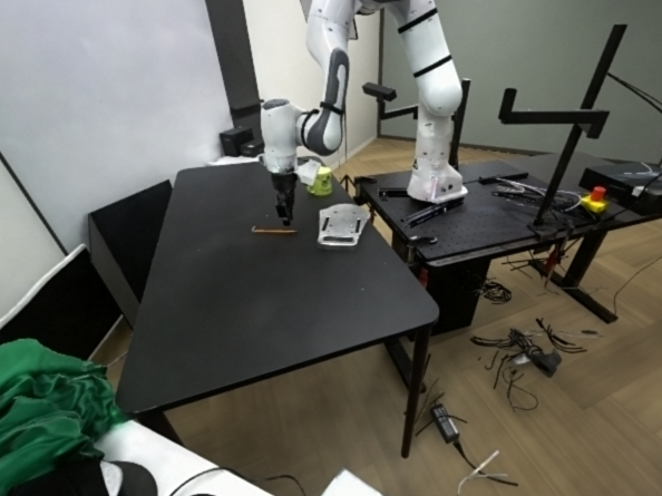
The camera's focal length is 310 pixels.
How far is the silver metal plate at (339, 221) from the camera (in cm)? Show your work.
Physical size ≈ 15.5 cm
Opposite edges: (319, 225), (365, 228)
Size in pixels = √((365 − 319)² + (228 − 225)²) = 46 px
Depth = focal length × physical size / size in pixels = 310 × 15.5 / 46 = 104.5 cm
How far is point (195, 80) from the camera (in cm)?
177.2
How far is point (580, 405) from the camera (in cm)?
136.8
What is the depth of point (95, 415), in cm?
53.8
